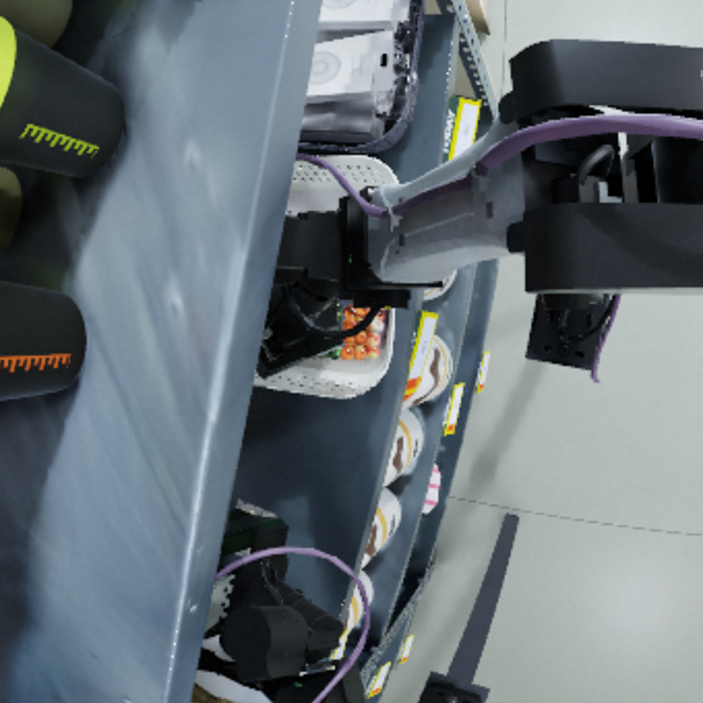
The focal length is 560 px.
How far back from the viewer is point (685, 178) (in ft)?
0.60

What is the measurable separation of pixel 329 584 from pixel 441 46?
2.250 feet

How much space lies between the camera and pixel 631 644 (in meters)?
1.37

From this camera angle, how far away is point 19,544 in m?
0.37

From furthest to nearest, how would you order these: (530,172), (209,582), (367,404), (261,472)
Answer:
(261,472) → (367,404) → (209,582) → (530,172)

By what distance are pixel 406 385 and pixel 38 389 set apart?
17.87 inches

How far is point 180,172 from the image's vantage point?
0.972 ft

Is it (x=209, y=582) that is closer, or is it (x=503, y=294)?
(x=209, y=582)

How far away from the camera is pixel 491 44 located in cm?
143.8

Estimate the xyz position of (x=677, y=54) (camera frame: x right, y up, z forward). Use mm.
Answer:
(126, 103, 166)

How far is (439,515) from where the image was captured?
4.585 feet

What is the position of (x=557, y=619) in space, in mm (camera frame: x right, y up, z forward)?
(610, -782, 1452)

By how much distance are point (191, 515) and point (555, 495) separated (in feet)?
4.44

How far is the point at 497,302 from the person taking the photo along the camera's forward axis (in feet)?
4.88

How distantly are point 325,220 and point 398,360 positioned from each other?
0.889ft

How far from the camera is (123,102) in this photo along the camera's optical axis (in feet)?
1.01

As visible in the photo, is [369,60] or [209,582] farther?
[369,60]
